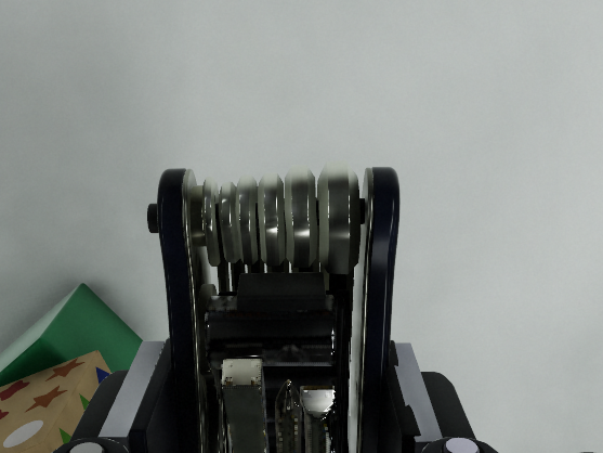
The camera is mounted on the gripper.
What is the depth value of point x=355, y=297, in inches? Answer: 6.0
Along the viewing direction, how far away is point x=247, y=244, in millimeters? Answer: 131
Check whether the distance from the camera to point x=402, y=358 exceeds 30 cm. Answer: no
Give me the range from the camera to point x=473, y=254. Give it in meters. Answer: 0.272
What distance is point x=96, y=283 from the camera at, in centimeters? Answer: 27.5
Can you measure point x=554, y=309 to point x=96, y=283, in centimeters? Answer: 17.2
